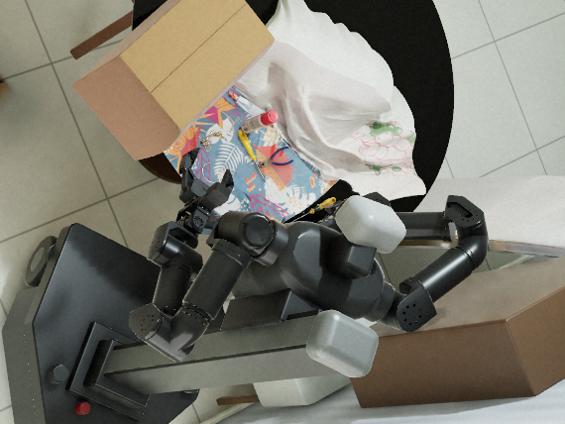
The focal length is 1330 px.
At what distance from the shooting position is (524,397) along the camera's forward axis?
3181mm

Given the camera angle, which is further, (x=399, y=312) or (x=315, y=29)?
(x=315, y=29)

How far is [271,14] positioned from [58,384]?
123.2 cm

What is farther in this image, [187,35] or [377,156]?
[377,156]

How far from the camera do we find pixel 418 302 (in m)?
3.200

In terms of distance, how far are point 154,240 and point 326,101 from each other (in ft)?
2.469

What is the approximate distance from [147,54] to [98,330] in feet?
3.244

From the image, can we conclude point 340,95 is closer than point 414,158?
Yes

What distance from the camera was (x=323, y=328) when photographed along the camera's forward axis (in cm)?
289.4

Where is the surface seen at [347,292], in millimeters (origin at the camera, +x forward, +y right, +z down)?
(3113, 152, 189)

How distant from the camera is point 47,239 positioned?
407.9 centimetres

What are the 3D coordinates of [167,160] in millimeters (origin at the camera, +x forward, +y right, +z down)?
(4431, -385, -170)

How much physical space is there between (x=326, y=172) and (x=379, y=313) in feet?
2.490

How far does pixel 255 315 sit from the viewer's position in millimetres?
3149

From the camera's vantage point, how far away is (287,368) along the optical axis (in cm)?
311.9

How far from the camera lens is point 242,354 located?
10.341 feet

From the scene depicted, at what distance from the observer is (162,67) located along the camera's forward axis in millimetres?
3271

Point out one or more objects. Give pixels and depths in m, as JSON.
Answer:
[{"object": "large brown cardboard box", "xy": [192, 39], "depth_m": 3.334}, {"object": "white cloth", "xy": [331, 96], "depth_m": 3.688}]
